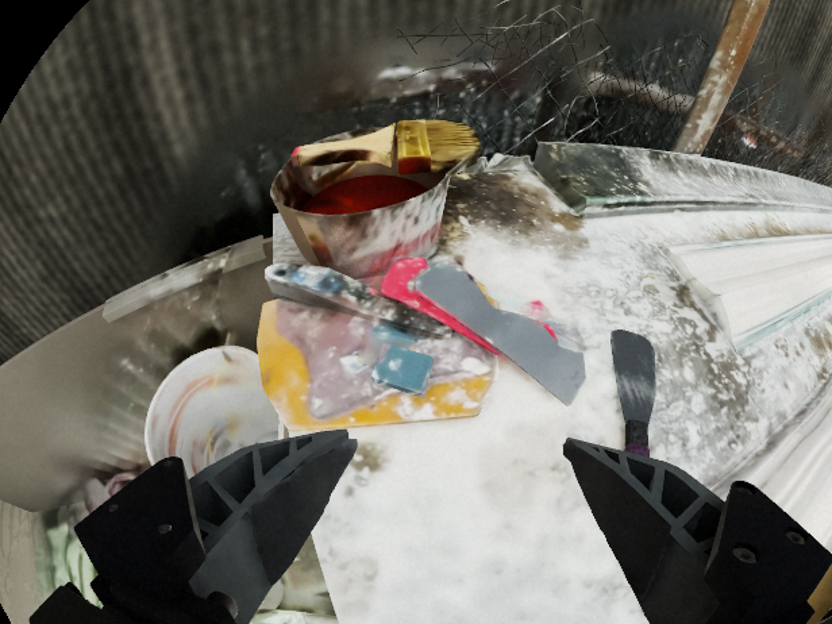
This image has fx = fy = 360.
* **EE-frame delta to the long dark slab located at 604,178:** 190 mm to the right; 198 mm up; 351 mm forward.
* **L/R of the flat orange sheet located at 323,351 w.r.t. gripper:** Left.
* **jaw alignment to the grey scraper located at 508,332:** 36 mm to the right; 14 mm up.
* **closer to fingertips, the paint-splattered knife located at 296,287 vs the paint brush located at 446,145:** The paint-splattered knife.
